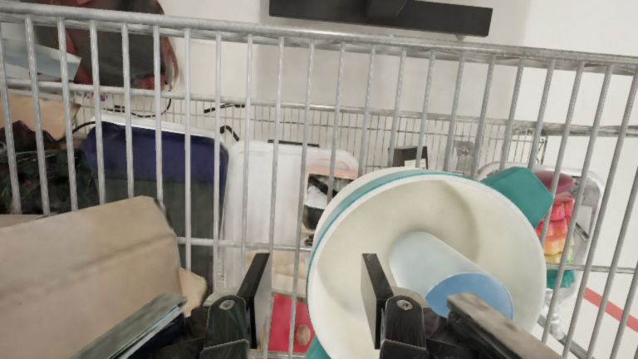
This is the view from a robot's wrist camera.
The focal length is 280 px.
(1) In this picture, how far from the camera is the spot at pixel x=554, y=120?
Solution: The depth of the spot at pixel x=554, y=120 is 35.3 inches.
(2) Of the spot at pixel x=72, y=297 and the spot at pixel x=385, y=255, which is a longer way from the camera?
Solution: Between the spot at pixel x=385, y=255 and the spot at pixel x=72, y=297, the one that lies farther from the camera is the spot at pixel x=385, y=255.
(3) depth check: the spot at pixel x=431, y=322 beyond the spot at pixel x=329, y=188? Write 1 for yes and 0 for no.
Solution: 0
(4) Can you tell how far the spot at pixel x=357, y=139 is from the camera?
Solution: Seen from the camera, the spot at pixel x=357, y=139 lies at a depth of 35.4 inches.
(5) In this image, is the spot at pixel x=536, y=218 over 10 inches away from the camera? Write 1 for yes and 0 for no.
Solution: 0
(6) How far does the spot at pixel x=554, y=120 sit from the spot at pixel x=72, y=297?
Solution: The segment joining the spot at pixel x=72, y=297 and the spot at pixel x=554, y=120 has a length of 47.1 inches.
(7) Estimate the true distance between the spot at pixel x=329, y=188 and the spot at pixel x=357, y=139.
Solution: Measured point to point, the spot at pixel x=329, y=188 and the spot at pixel x=357, y=139 are 28.6 inches apart.
